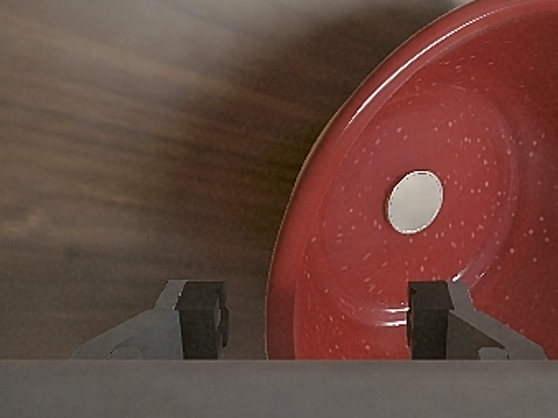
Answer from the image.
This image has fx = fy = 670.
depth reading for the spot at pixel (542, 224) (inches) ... 10.1
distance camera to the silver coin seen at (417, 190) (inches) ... 9.2
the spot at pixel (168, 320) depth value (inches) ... 6.2
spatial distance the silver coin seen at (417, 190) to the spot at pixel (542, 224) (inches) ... 2.4
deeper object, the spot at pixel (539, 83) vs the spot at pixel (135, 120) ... spot at pixel (539, 83)
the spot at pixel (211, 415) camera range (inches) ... 4.4
